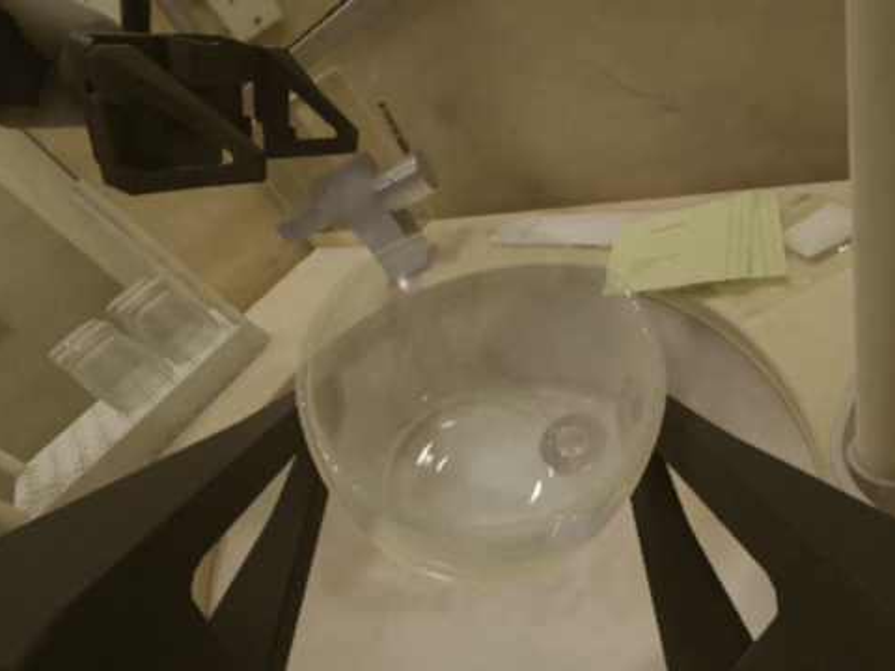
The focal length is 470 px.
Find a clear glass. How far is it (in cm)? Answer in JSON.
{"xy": [431, 403], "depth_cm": 14.7}
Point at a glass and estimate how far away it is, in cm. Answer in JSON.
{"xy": [97, 366], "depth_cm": 47.5}
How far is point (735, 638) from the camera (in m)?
0.086
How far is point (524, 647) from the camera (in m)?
0.308
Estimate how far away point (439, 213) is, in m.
0.563
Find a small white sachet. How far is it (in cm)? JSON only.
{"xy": [808, 237], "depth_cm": 25.2}
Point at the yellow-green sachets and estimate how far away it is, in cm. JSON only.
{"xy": [726, 226], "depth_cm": 27.7}
